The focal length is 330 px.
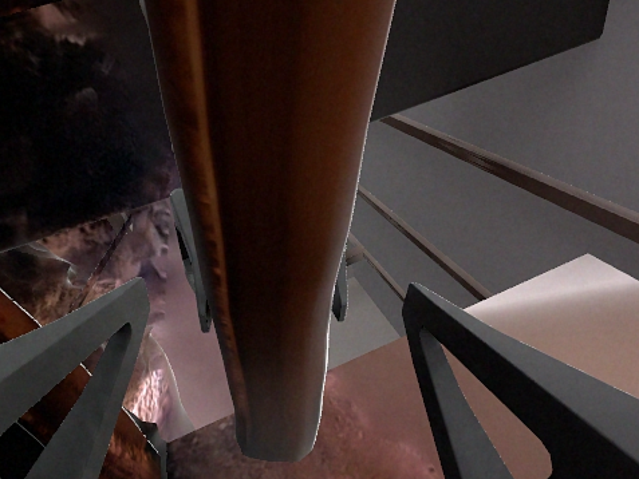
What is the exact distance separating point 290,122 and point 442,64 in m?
1.817

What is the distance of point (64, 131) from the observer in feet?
3.602

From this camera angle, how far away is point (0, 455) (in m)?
0.234

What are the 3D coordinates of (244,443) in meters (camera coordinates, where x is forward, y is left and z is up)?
(0.287, 0.068, -0.174)

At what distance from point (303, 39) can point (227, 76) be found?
1.9cm

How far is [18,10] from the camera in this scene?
64.4 cm

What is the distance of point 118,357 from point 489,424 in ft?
1.799

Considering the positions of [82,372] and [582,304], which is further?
[582,304]

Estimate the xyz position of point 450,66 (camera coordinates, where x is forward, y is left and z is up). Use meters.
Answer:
(1.629, -0.604, 0.837)

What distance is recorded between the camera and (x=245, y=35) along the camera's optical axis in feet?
0.217

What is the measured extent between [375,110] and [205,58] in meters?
1.642

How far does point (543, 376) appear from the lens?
68mm

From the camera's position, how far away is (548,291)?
0.667 m

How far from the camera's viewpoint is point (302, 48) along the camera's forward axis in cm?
7.1

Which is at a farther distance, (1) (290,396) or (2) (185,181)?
(1) (290,396)

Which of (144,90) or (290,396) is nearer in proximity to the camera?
(290,396)

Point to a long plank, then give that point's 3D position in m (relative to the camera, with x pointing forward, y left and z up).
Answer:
(255, 67), at (0.071, 0.015, 0.039)

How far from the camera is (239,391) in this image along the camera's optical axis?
0.207m
